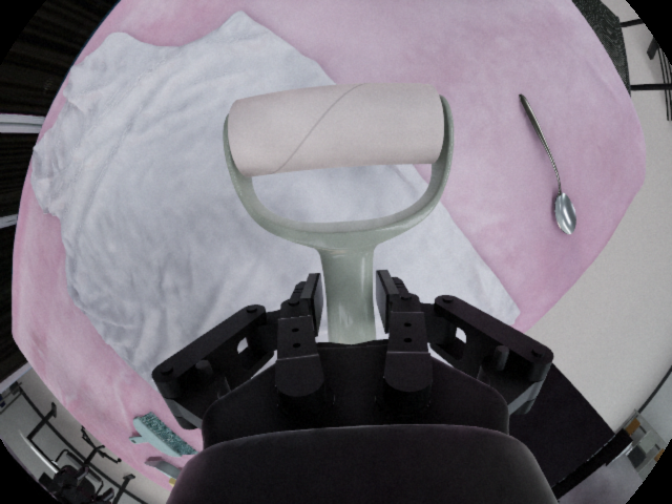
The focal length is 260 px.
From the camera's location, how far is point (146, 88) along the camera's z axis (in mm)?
184

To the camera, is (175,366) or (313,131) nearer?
(175,366)

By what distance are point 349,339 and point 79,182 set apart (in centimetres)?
35.9

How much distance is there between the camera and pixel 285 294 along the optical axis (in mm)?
244

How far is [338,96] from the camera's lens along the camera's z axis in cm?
10.5

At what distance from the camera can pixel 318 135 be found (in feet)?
0.358

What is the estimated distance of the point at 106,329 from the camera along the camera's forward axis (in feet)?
0.872

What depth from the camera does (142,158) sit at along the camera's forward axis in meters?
0.208

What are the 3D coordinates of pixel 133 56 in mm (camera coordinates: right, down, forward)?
(-224, -217, 173)

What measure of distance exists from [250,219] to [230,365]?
160mm

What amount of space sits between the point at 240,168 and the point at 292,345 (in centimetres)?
8.9

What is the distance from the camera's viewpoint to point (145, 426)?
12.70 inches

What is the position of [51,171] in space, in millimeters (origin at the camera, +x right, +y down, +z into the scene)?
(-398, -113, 203)

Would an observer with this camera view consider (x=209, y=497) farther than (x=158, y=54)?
No

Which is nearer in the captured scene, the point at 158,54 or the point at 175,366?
the point at 175,366

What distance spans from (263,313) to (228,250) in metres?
0.145

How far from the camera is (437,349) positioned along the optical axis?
0.352 feet

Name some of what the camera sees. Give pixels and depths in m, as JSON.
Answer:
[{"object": "green lint roller", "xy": [371, 140], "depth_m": 0.110}, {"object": "metal spoon", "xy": [567, 224], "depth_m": 0.220}, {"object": "green brush", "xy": [163, 443], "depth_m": 0.333}]
